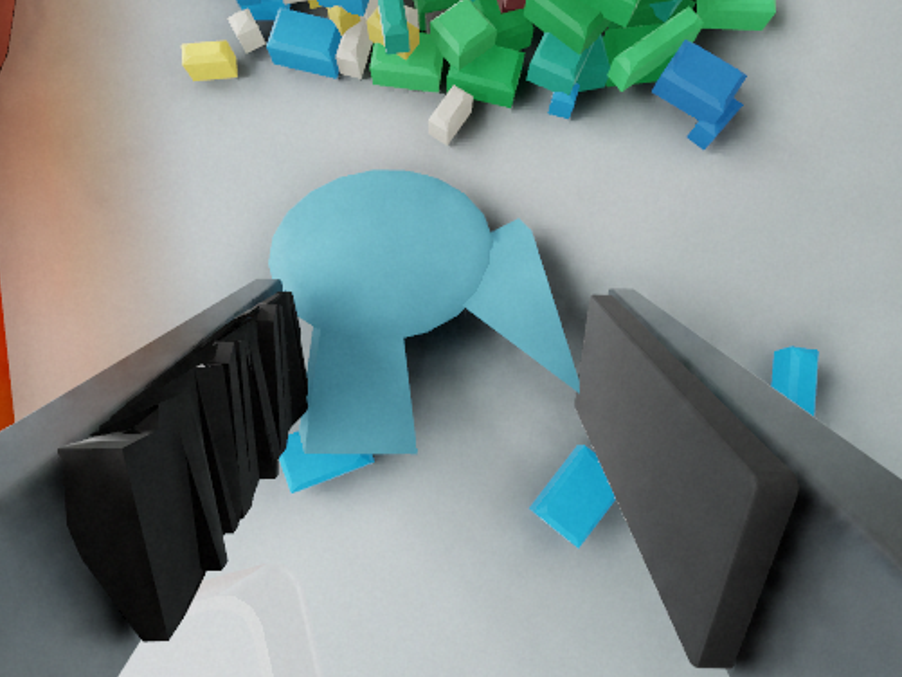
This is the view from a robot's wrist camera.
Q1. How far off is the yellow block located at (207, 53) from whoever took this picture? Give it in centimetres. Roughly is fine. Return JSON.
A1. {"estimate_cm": 9}

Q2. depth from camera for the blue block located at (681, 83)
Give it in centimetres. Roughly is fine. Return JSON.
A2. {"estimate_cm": 9}

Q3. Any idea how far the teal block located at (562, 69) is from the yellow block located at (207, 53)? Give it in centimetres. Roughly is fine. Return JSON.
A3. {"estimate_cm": 6}

